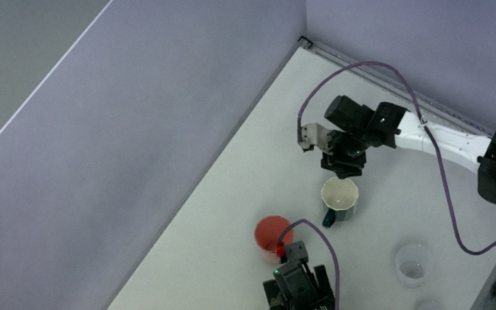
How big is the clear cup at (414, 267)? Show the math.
Real size ≈ 10.5 cm
Edge pixels: (414, 243), (414, 287)
Size in pixels = 287 − 243 = 44 px
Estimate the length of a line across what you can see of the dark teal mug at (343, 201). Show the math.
Real size ≈ 7.9 cm
Edge pixels: (322, 203), (357, 201)
Size in pixels = √((357 − 322)² + (203 − 201)²) = 35 px
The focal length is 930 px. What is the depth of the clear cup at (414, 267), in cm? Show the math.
Distance from the camera = focal length × real size / size in pixels = 930 × 10.5 / 44 = 221.9 cm
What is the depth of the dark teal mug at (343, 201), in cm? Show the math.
Distance from the camera = focal length × real size / size in pixels = 930 × 7.9 / 35 = 209.9 cm
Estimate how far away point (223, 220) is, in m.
2.238
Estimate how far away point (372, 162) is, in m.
2.276
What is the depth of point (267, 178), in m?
2.277
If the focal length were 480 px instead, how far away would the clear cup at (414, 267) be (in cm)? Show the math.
Distance from the camera = focal length × real size / size in pixels = 480 × 10.5 / 44 = 114.5 cm
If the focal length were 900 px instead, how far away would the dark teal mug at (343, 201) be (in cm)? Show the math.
Distance from the camera = focal length × real size / size in pixels = 900 × 7.9 / 35 = 203.1 cm
